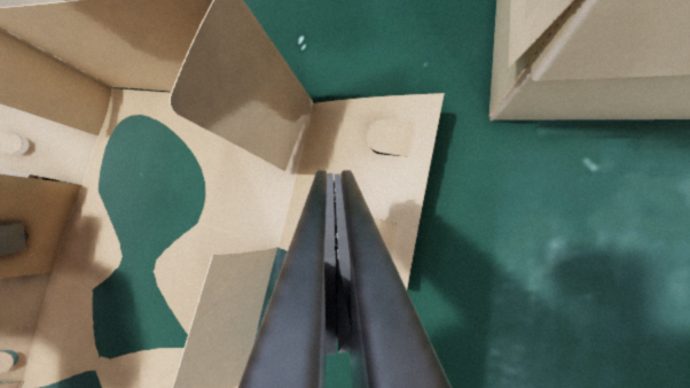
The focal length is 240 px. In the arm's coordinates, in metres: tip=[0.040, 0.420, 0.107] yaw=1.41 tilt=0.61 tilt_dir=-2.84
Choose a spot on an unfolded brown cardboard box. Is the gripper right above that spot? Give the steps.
Unfolded brown cardboard box: at (269, 175)
Spot straight below the gripper: (359, 211)
Gap right in the picture: about -0.069 m
Gap up in the picture: about 0.029 m
Picture right, in the arm's axes = (cos(yaw), sin(yaw)) = (cos(1.41), sin(1.41)) = (0.160, 0.987)
Picture up, in the arm's axes = (-sin(yaw), cos(yaw)) = (-0.987, 0.160)
Move = gap right * picture right + gap up * picture up = -0.069 * (0.160, 0.987) + 0.029 * (-0.987, 0.160) = (-0.040, -0.063) m
New position = tip + move = (0.040, 0.420) + (-0.040, -0.063) = (0.000, 0.357) m
Distance to move = sqrt((-0.040)^2 + (-0.063)^2) = 0.075 m
Lined up (within 0.02 m)? 0.075 >= 0.02, so no
